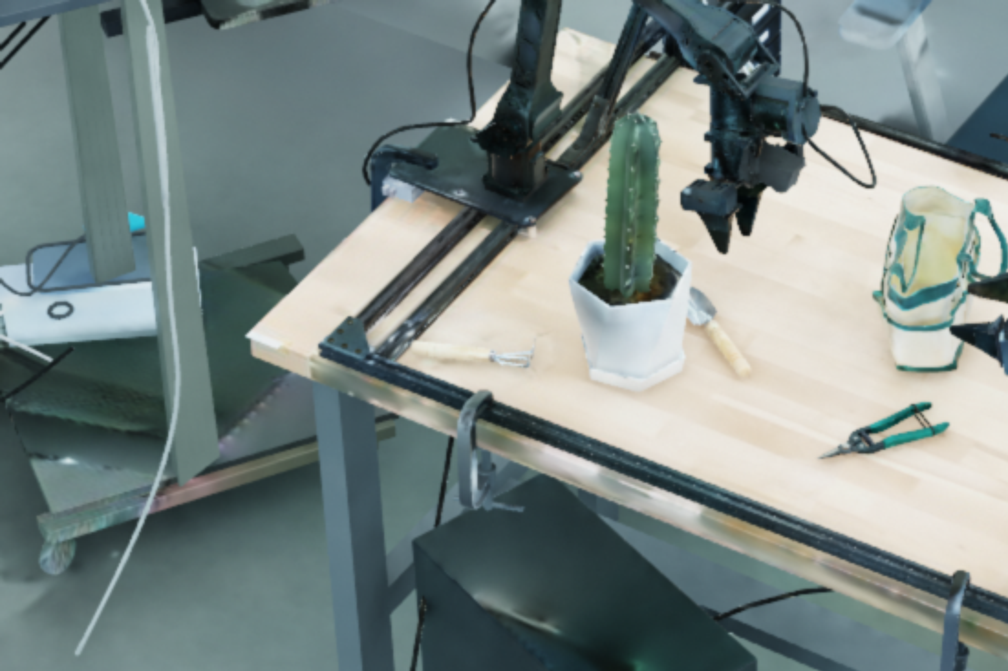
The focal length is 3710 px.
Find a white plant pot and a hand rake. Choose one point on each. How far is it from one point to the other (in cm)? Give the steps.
White plant pot: pixel (646, 335), depth ≈ 439.9 cm
Hand rake: pixel (428, 346), depth ≈ 449.2 cm
Difference in the image plane ≈ 26.5 cm
Depth difference = 449.2 − 439.9 = 9.3 cm
Distance = √(difference in the image plane² + depth difference²) = √(26.5² + 9.3²) = 28.1 cm
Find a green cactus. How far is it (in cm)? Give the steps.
Position in the image: (628, 253)
Edge pixels: (603, 202), (658, 203)
Apparent span = √((658 − 603)² + (203 − 202)²) = 55 px
Physical span ≈ 6.4 cm
Depth = focal length × physical span / apparent span = 3710 × 6.4 / 55 = 431.7 cm
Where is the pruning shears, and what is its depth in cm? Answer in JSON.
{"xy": [926, 434], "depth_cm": 438.4}
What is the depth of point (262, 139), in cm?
623.7
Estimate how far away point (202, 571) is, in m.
5.458
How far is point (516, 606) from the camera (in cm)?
470.7
